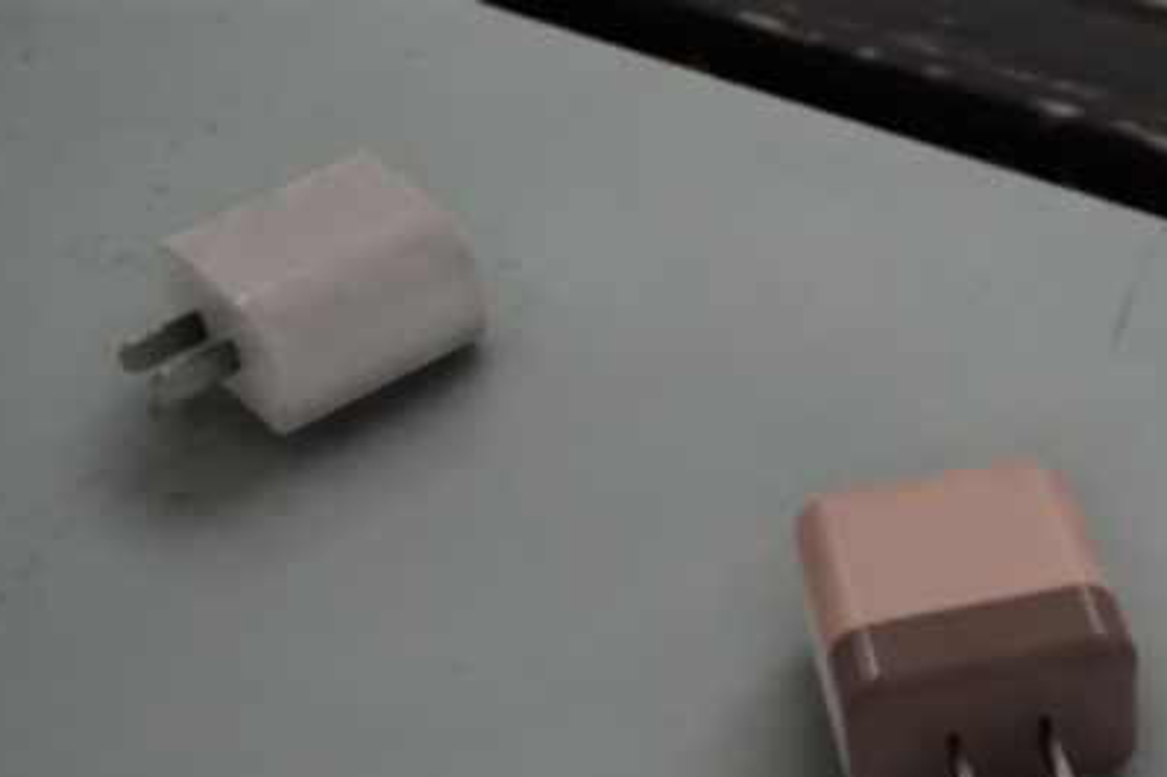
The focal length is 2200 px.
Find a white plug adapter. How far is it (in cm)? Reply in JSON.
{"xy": [238, 285], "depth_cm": 37.6}
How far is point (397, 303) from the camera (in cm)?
38.4
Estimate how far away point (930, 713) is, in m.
0.294
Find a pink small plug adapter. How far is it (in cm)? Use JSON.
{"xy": [951, 652], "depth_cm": 29.4}
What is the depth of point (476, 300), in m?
0.395
